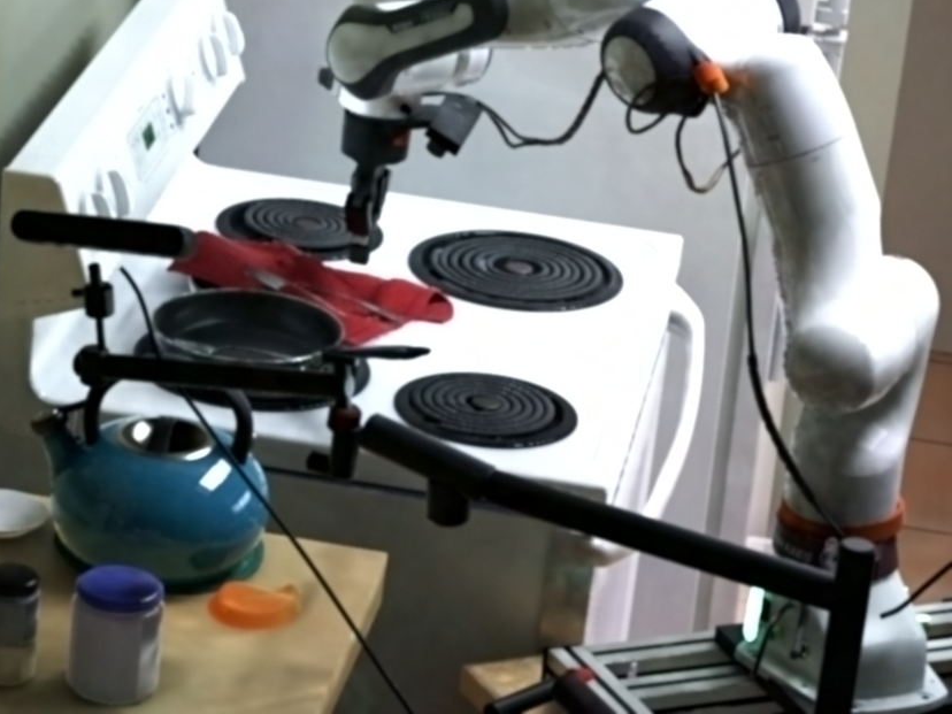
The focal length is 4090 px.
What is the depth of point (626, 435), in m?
4.232
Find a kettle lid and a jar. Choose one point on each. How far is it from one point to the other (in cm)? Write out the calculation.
Kettle lid: at (150, 434), depth ~ 382.1 cm
Jar: at (8, 595), depth ~ 353.0 cm
Difference in the image plane ~ 16.6 cm
Depth difference = 382.1 - 353.0 = 29.1 cm
Straight-line distance = sqrt(difference in the image plane**2 + depth difference**2) = sqrt(16.6**2 + 29.1**2) = 33.5 cm
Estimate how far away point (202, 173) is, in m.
4.811
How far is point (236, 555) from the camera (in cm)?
376.9
